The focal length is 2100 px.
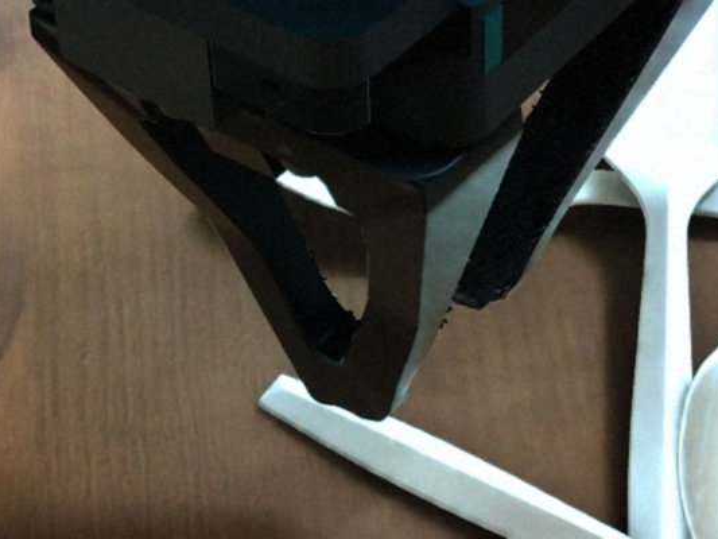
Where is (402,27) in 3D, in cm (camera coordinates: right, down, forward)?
(0.5, -2.6, 23.0)

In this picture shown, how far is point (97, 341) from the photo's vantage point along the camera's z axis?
0.40 meters

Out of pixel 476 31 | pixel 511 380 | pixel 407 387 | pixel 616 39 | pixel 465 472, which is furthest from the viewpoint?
pixel 511 380

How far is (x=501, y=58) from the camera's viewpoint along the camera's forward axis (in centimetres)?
24.6

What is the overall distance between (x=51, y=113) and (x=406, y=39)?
0.23 m

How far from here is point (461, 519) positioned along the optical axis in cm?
36.3

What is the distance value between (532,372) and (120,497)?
79 millimetres

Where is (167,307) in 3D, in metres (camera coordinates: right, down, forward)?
(-0.037, 0.007, 0.407)

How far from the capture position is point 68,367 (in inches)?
15.60

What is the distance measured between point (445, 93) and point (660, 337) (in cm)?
14.3

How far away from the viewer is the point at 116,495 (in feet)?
1.22

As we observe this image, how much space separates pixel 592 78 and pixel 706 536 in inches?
3.57

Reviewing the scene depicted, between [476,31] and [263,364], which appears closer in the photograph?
[476,31]

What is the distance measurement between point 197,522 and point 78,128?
119 millimetres

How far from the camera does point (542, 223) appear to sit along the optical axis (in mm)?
319

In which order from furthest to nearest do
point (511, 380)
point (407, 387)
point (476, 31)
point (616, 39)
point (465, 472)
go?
point (511, 380) → point (465, 472) → point (407, 387) → point (616, 39) → point (476, 31)

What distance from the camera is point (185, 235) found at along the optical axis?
0.42 m

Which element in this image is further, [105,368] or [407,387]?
[105,368]

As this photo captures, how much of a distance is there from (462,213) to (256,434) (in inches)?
4.90

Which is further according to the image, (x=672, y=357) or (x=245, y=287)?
(x=245, y=287)

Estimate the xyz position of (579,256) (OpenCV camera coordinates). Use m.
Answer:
(0.043, -0.003, 0.413)

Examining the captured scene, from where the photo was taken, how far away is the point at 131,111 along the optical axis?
0.936ft

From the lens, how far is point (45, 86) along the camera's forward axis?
0.46m
